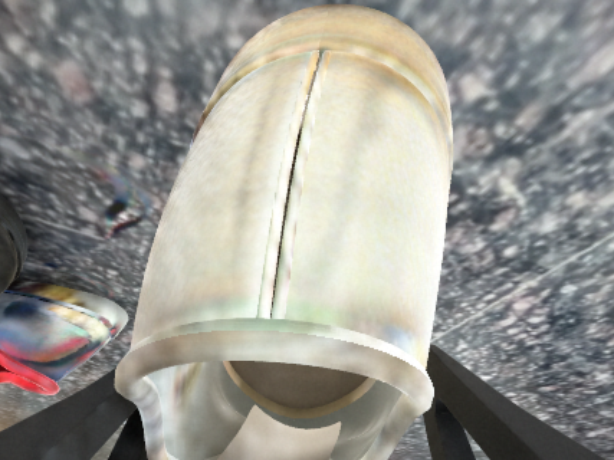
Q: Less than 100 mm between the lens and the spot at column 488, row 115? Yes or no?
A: no
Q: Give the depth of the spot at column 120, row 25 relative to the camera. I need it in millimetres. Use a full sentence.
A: Seen from the camera, the spot at column 120, row 25 lies at a depth of 168 mm.
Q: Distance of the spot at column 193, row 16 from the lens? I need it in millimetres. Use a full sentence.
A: The distance from the camera to the spot at column 193, row 16 is 166 mm.
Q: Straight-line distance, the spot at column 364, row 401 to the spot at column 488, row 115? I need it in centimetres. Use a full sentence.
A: Measured point to point, the spot at column 364, row 401 and the spot at column 488, row 115 are 18.0 cm apart.
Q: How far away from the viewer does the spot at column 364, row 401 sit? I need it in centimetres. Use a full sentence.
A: From where the picture was taken, the spot at column 364, row 401 is about 22.3 cm away.
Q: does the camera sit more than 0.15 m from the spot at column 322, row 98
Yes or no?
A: no
